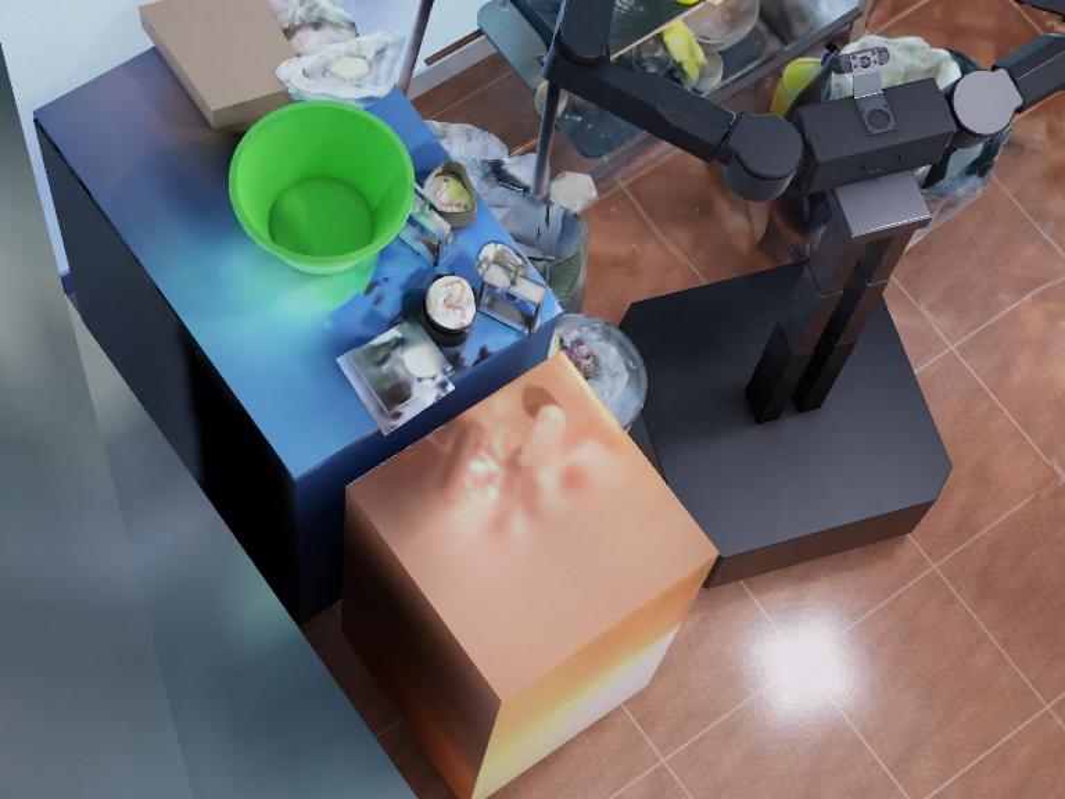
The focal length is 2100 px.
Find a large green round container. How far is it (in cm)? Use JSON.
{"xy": [334, 154], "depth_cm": 381.4}
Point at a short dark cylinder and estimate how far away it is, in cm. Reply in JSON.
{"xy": [443, 323], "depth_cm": 369.7}
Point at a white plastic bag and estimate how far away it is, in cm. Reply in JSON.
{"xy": [380, 60], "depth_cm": 393.4}
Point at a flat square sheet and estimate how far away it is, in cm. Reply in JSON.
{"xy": [391, 419], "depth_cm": 368.6}
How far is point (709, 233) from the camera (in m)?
4.92
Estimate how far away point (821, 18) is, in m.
5.01
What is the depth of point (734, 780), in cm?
441.6
